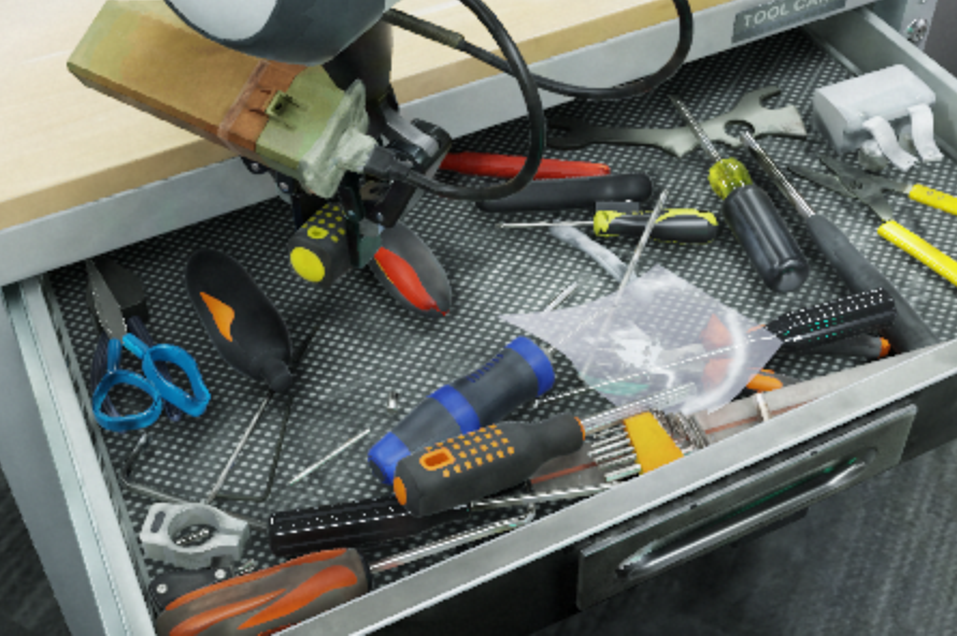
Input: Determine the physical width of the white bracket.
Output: 7.0 centimeters
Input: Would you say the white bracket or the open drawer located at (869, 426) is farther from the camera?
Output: the white bracket
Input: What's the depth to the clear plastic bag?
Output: 75.0 centimeters
